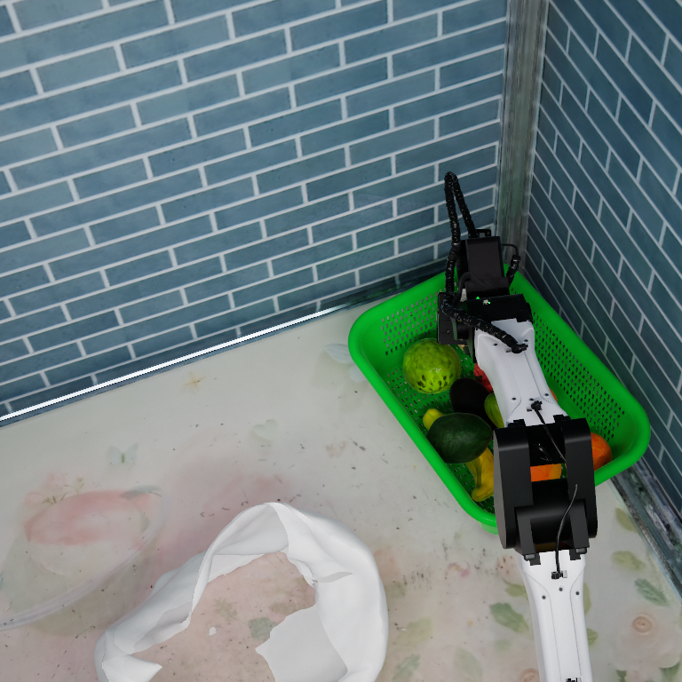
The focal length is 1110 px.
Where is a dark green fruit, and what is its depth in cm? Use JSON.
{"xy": [473, 432], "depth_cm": 137.7}
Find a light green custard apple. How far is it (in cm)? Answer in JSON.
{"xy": [434, 367], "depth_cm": 146.8}
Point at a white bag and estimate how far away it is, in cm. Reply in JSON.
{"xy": [350, 647], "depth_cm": 116.9}
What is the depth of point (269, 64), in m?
1.272
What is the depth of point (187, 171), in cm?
135.1
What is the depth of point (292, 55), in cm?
127.5
